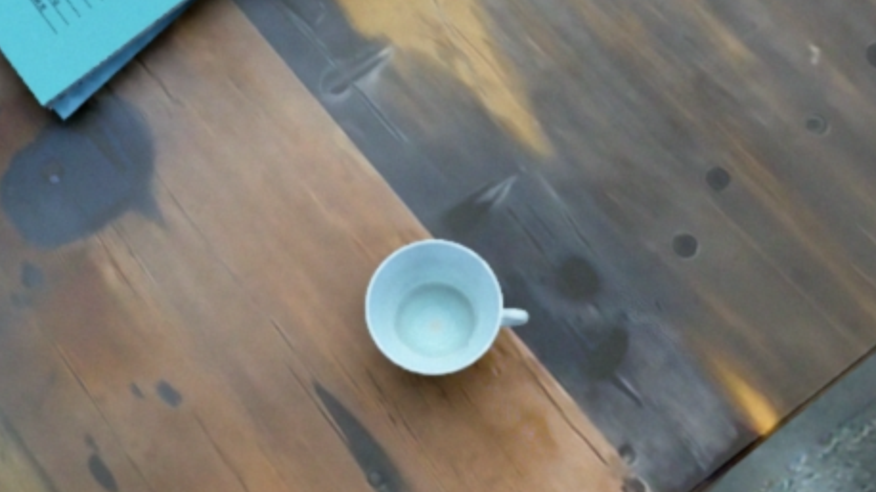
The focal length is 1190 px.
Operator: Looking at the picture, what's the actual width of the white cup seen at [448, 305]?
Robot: about 8.7cm
